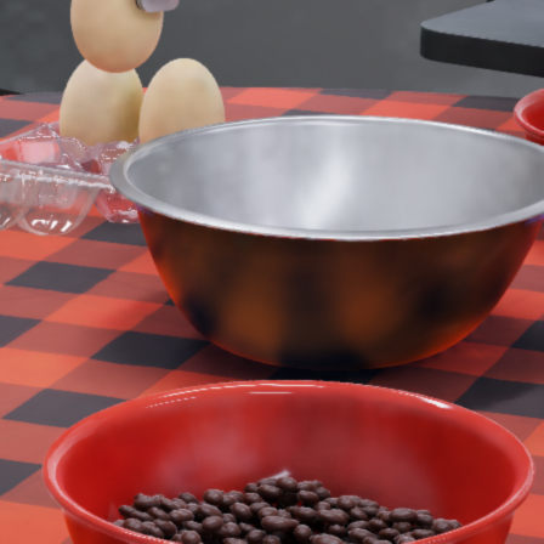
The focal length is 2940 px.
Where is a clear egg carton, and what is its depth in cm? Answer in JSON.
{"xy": [66, 186], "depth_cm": 136.9}
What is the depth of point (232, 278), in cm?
119.7
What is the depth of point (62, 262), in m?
1.385
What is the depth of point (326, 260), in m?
1.175
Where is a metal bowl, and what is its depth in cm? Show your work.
Position in the image: (374, 250)
Edges: (147, 242), (533, 242)
Size in the image = 533 − 147 = 386 px
True size ≈ 16.0 cm
Depth = focal length × true size / size in the image = 2940 × 16.0 / 386 = 121.9 cm
